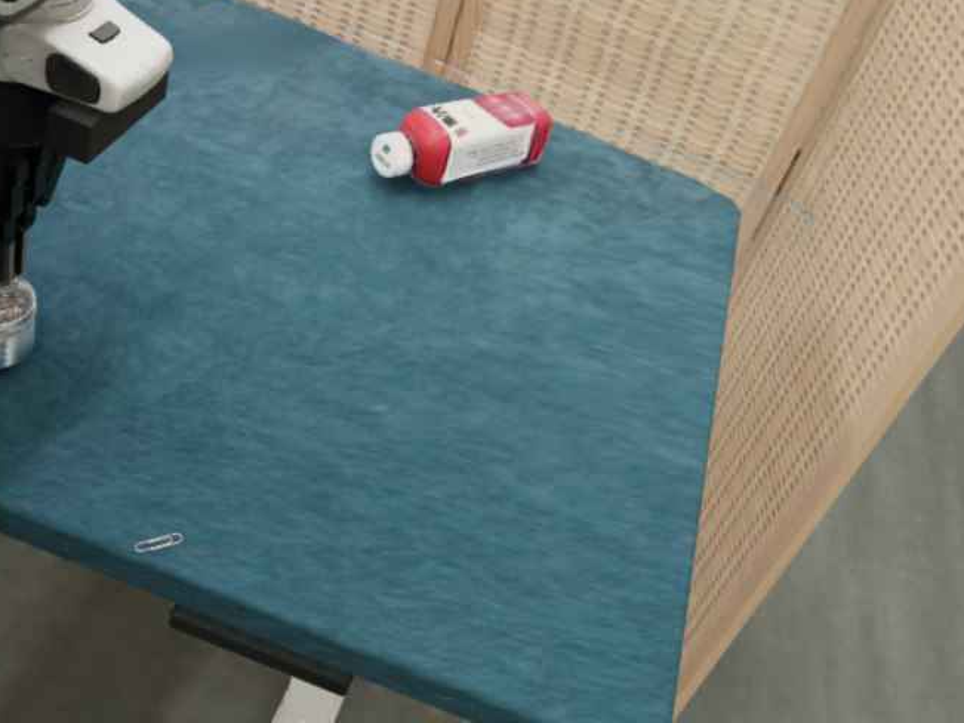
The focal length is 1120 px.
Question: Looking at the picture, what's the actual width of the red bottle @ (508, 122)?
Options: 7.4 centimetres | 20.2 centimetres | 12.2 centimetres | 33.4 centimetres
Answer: 7.4 centimetres

